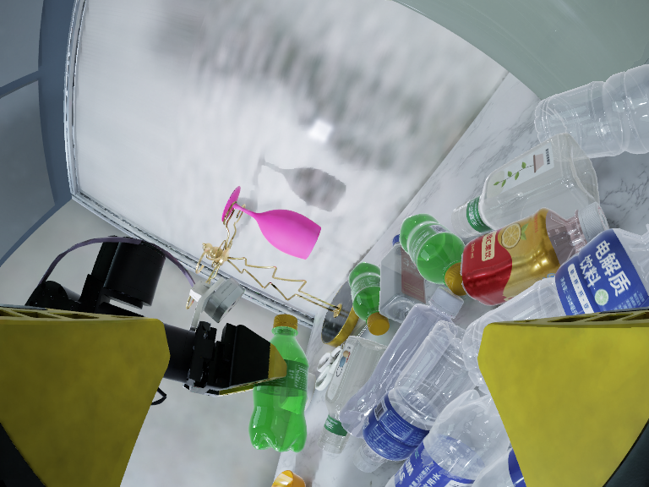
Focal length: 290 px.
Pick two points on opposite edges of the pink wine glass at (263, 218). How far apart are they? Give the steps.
Actual size ≈ 16.6 cm
Edges: (234, 204), (315, 244)
Size in pixels = √((315 − 234)² + (244 − 204)²) = 90 px
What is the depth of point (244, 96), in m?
0.496
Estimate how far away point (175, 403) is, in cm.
54.6
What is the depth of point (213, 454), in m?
0.505
